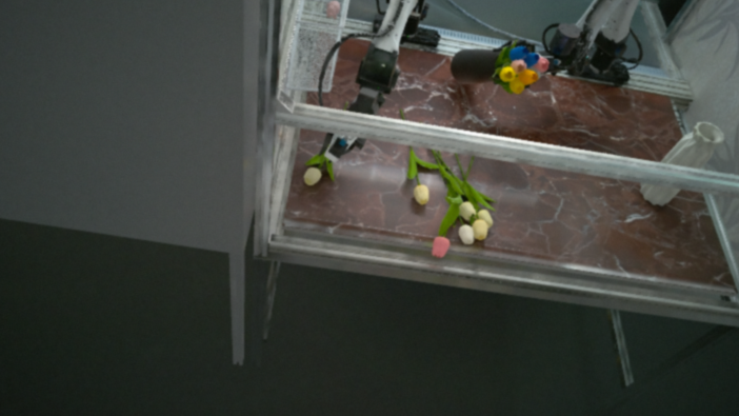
what depth is the cream tulip at (419, 194) at
A. 5 feet
B. 9 feet
C. 37 feet
D. 18 feet
A
what depth is the black vase at (474, 72) at
A. 5 feet
B. 11 feet
A
what depth is point (653, 383) at
A. 2 feet
B. 6 feet
C. 3 feet
D. 1 foot
B
